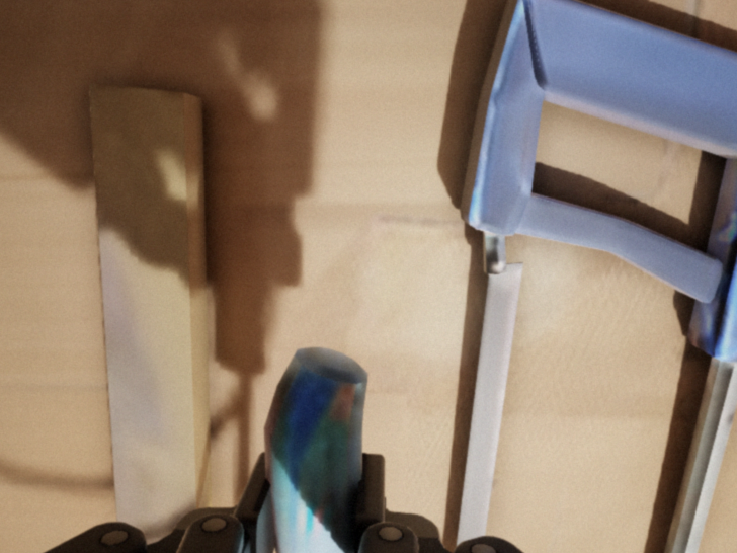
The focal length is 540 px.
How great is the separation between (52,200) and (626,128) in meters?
0.22

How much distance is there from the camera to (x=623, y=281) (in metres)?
0.22

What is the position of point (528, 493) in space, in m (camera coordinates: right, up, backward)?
(0.070, -0.094, -0.237)

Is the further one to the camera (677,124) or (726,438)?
(726,438)

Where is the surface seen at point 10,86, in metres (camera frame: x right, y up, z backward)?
(-0.135, 0.072, -0.205)

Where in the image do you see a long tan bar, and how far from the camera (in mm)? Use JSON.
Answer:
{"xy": [171, 382], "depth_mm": 207}

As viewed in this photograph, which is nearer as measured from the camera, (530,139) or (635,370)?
(530,139)

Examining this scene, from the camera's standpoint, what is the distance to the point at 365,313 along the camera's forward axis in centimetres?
22.1

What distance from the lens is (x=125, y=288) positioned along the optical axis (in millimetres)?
200

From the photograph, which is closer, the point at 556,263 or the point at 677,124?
the point at 677,124

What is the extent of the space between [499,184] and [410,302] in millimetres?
61

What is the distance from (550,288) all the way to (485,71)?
8.7 centimetres

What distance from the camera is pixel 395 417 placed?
23.1 centimetres

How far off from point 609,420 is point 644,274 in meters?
0.06

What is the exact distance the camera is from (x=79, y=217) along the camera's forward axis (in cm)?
21.5

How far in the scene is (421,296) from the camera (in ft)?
0.72

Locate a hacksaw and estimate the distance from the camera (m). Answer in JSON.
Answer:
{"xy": [534, 25], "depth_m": 0.173}

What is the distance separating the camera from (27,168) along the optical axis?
211 millimetres

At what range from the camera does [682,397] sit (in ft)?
0.74
